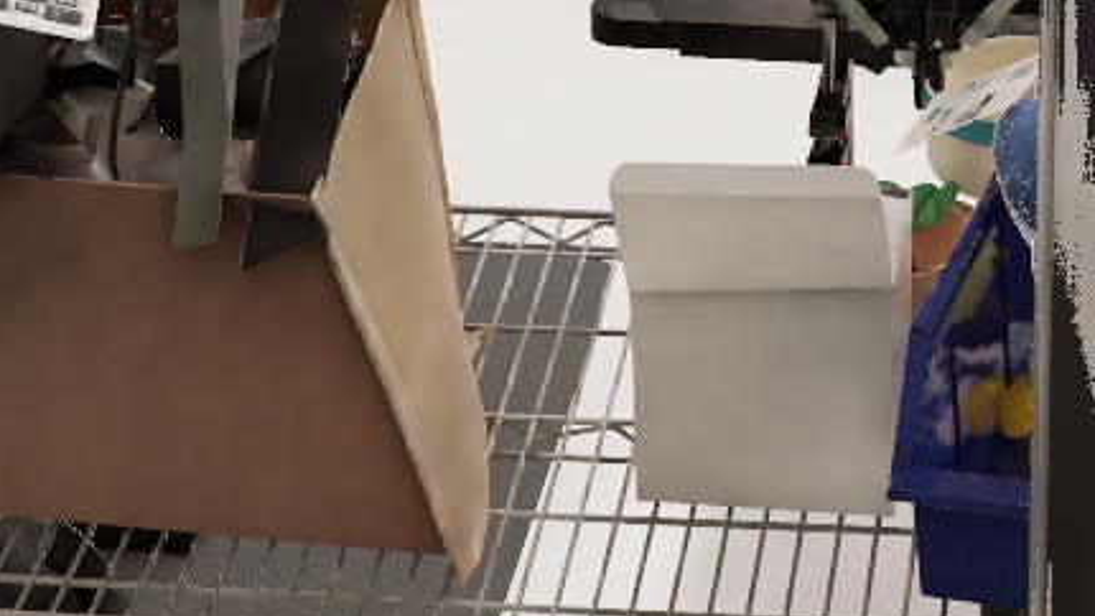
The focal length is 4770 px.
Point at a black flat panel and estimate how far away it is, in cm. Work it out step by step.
Pixel: (296, 70)
Edge pixels: (273, 46), (348, 60)
Span in the image = √((348 - 273)² + (60 - 46)²) = 76 px
Real span ≈ 4.2 cm
Depth = focal length × real span / span in the image = 4770 × 4.2 / 76 = 263.6 cm
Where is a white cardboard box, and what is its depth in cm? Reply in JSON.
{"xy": [770, 253], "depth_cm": 246.5}
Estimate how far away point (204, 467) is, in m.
2.549
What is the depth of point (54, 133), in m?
2.640
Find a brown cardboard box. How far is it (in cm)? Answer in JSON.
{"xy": [87, 311], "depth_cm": 252.5}
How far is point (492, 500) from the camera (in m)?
4.139
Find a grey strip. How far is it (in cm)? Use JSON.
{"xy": [210, 77], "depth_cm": 249.9}
